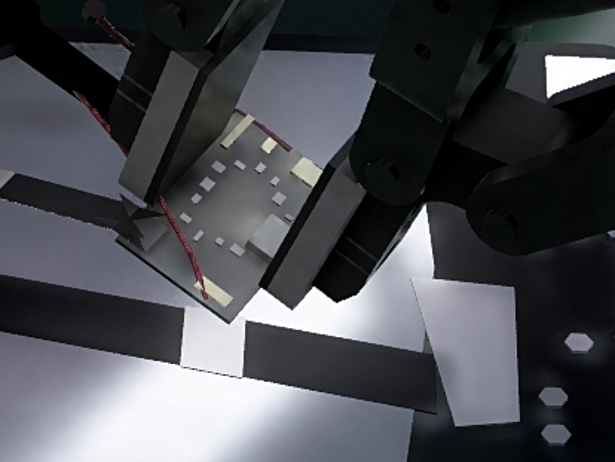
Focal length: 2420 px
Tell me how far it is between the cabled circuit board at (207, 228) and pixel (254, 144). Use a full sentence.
The 3D distance between the cabled circuit board at (207, 228) and pixel (254, 144) comes to 2.0 centimetres.

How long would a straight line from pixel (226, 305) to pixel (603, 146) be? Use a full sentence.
A string stretched from pixel (226, 305) to pixel (603, 146) would measure 7.9 centimetres.

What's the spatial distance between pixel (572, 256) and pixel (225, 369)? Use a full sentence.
The 3D distance between pixel (572, 256) and pixel (225, 369) comes to 7.2 centimetres.

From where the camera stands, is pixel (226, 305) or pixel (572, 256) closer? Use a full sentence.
Depth-wise, of pixel (226, 305) and pixel (572, 256), the nearer is pixel (226, 305).

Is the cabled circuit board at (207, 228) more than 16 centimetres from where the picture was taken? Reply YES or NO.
YES.

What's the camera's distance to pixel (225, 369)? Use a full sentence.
The distance from the camera to pixel (225, 369) is 42.4 centimetres.

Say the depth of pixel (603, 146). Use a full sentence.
Pixel (603, 146) has a depth from the camera of 31.9 centimetres.

